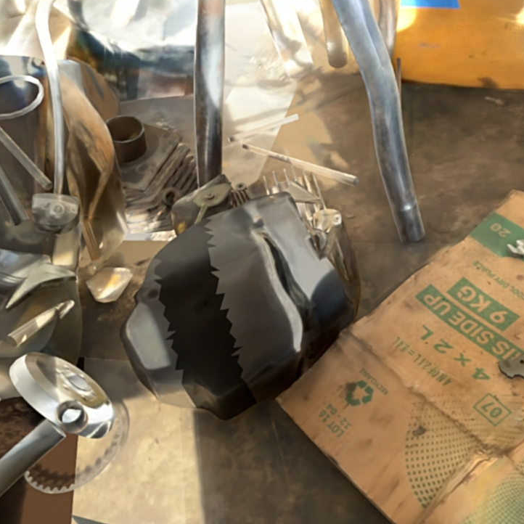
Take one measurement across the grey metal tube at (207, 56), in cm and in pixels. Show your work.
True span: about 4.9 cm
Edges: (194, 56), (224, 57)
Span in pixels = sqrt((224 - 194)^2 + (57 - 56)^2) = 30 px
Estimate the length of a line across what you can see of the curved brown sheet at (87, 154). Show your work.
True span: about 34.7 cm
Edges: (63, 59), (112, 251)
Span in pixels = sqrt((112 - 63)^2 + (251 - 59)^2) = 198 px
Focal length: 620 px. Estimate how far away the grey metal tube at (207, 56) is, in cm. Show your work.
Depth = focal length * true span / span in pixels = 620 * 4.9 / 30 = 101.3 cm
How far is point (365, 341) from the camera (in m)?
0.83
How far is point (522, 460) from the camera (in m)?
0.69
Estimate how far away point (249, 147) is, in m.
1.14
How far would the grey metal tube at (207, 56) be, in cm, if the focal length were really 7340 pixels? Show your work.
Depth = focal length * true span / span in pixels = 7340 * 4.9 / 30 = 1198.9 cm
